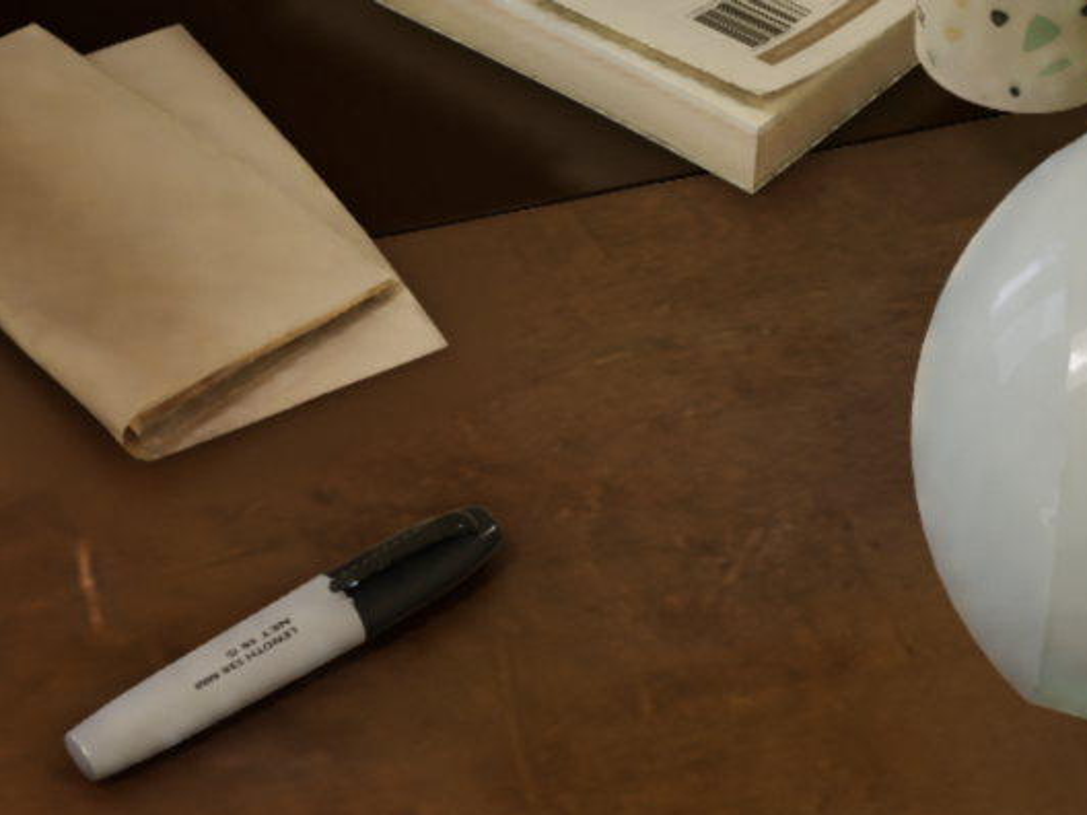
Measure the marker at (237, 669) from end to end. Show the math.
Real size ~ 8.7 cm
Edges: (76, 765), (351, 602)
Size in pixels = sqrt((351 - 76)**2 + (765 - 602)**2) = 320 px
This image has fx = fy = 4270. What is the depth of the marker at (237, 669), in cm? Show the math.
Distance = focal length * real size / size in pixels = 4270 * 8.7 / 320 = 116.1 cm
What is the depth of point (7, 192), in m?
1.25
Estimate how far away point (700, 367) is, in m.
1.23
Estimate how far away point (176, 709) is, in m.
1.12
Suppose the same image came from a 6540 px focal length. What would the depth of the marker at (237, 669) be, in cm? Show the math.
Distance = focal length * real size / size in pixels = 6540 * 8.7 / 320 = 177.8 cm
